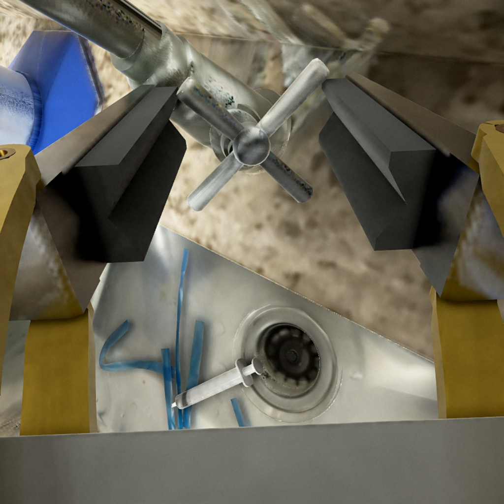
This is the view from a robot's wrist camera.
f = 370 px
Say whether the blue strip at pixel (199, 344) is less than 31 inches from the pincer tips. Answer yes or no.
yes

how much left or right till im lined up with the syringe at pixel (221, 380)
That's 1.1 inches left.

